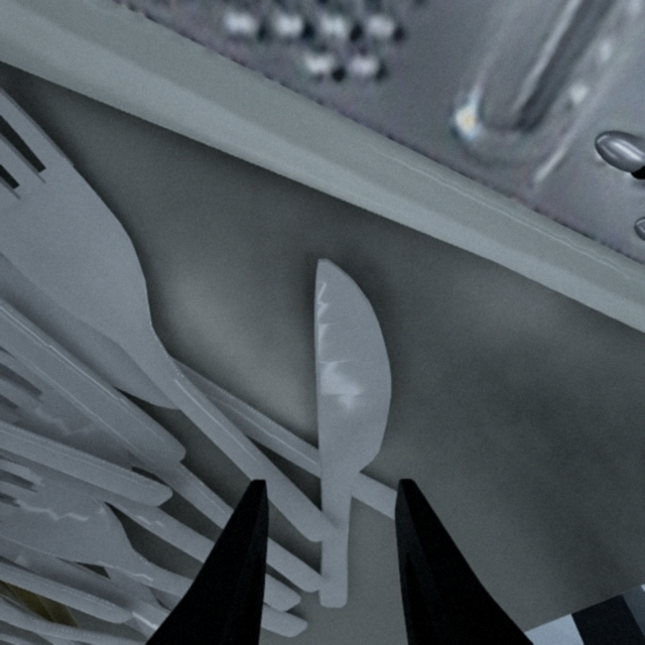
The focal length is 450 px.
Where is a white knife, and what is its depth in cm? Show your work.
Location: (353, 409)
Edge pixels: (318, 433), (383, 432)
Size in the image = √((383 − 318)² + (433 − 432)²) = 65 px
True size ≈ 1.8 cm
Distance = focal length × true size / size in the image = 450 × 1.8 / 65 = 12.5 cm
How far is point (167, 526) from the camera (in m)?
0.140
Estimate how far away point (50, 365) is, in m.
0.108
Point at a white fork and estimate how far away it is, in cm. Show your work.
Location: (154, 455)
Edge pixels: (71, 403), (95, 373)
Size in the image = √((95 − 71)² + (403 − 373)²) = 38 px
True size ≈ 1.0 cm
Distance = focal length × true size / size in the image = 450 × 1.0 / 38 = 11.8 cm
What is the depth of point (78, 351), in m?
0.112
